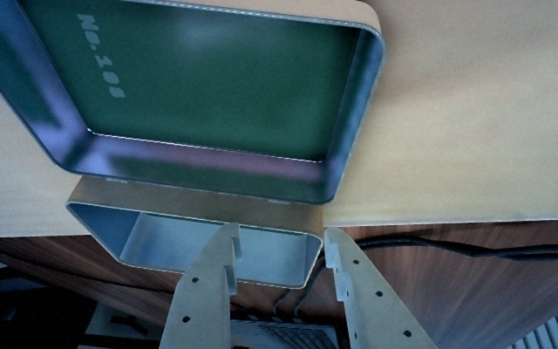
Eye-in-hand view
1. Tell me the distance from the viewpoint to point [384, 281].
0.075 m.
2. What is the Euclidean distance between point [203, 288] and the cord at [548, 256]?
My estimate is 0.215 m.
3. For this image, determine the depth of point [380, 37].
Estimated at 0.071 m.
